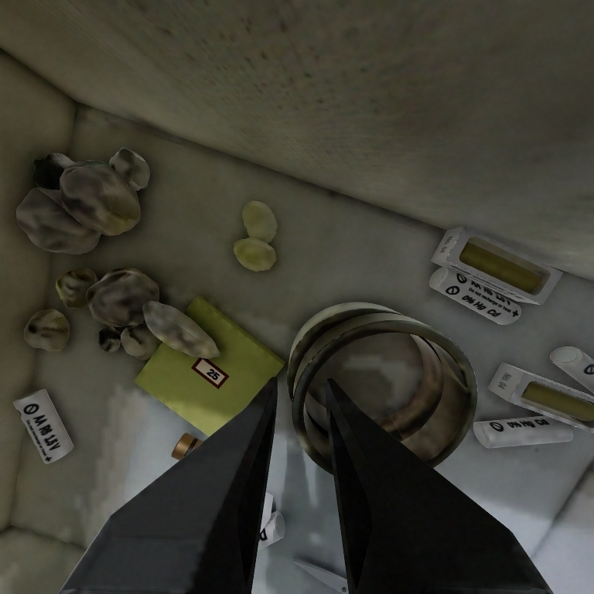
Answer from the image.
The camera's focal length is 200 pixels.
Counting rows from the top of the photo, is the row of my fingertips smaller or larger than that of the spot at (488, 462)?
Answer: smaller
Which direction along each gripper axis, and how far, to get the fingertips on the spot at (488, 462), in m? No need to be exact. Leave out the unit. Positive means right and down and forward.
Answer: (+0.13, +0.08, +0.01)
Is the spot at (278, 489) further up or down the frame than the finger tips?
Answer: down
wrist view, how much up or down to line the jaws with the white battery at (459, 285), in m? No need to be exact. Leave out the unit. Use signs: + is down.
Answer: -0.05
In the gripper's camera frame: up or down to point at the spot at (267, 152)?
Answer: up
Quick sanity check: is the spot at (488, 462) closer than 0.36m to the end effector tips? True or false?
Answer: true
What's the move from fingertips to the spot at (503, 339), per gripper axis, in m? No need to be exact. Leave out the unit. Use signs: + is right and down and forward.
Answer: (+0.13, -0.01, +0.03)
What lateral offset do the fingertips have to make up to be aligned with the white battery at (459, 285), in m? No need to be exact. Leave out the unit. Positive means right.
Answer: +0.09
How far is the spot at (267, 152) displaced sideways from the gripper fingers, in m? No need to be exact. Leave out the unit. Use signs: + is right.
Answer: -0.02
